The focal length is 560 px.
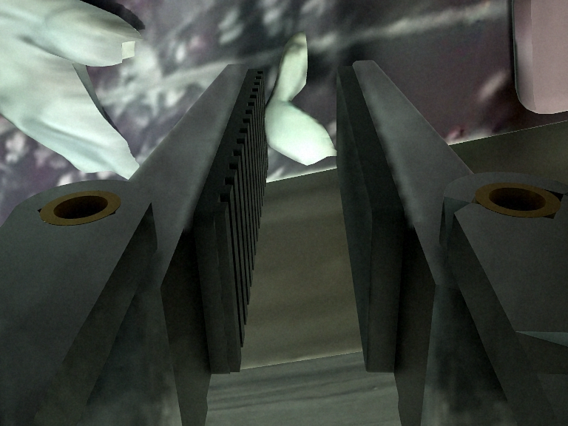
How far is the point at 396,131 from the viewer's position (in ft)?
0.231

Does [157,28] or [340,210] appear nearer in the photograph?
[157,28]

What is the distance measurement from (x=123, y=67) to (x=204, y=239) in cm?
8.8

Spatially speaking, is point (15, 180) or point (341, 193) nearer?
point (341, 193)

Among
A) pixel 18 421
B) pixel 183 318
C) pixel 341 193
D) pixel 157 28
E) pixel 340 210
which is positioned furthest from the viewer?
pixel 340 210

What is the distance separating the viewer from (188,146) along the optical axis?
0.223ft

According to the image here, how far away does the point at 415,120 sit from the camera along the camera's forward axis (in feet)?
0.243

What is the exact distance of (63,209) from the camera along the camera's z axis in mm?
44

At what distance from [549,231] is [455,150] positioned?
0.105 metres

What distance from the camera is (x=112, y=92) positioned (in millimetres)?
132

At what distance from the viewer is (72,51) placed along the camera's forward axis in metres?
0.120

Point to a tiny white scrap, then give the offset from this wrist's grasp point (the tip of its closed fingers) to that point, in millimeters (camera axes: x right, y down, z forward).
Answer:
(301, 126), offset (0, 2, -2)

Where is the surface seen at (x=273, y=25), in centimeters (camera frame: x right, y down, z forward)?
(-0.2, -4.1, 12.3)

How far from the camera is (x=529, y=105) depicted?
0.120m

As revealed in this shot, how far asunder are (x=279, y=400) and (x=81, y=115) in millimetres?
240

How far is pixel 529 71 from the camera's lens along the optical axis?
0.379 feet

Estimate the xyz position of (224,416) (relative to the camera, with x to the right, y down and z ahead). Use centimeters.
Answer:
(-3.5, 12.1, 33.3)

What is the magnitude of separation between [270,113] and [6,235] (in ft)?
0.246
